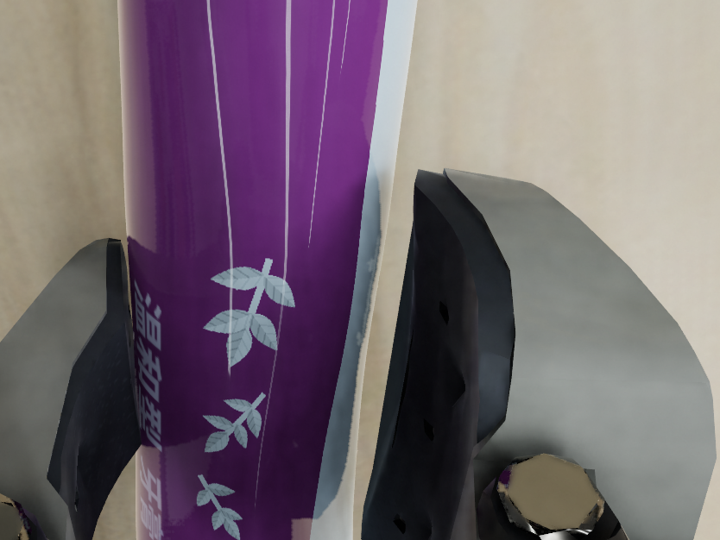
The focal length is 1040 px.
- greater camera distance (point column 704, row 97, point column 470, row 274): point column 704, row 97
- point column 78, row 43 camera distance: 0.142m
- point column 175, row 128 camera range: 0.094m
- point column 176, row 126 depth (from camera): 0.094m
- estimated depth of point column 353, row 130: 0.096m
